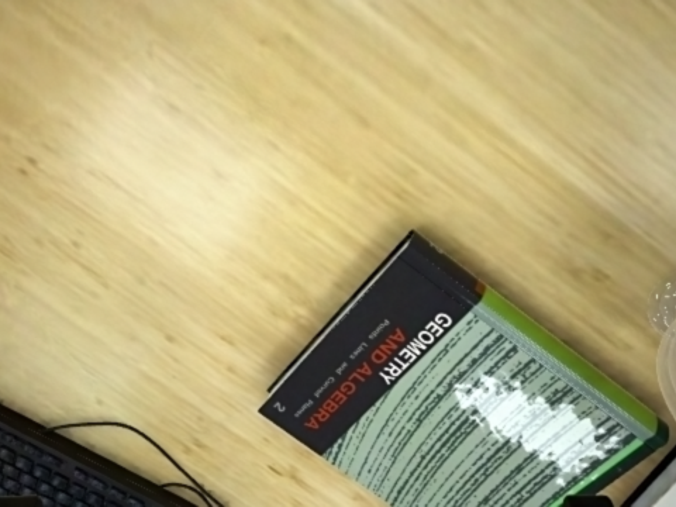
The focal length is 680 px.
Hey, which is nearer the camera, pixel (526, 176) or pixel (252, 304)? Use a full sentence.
Between pixel (526, 176) and pixel (252, 304), the one that comes first in depth is pixel (526, 176).
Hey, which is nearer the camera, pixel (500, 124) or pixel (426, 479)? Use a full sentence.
Between pixel (500, 124) and pixel (426, 479), the one that comes first in depth is pixel (500, 124).
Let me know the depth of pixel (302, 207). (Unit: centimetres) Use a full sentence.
Relative to the camera, pixel (302, 207) sits at a depth of 51.2 cm.
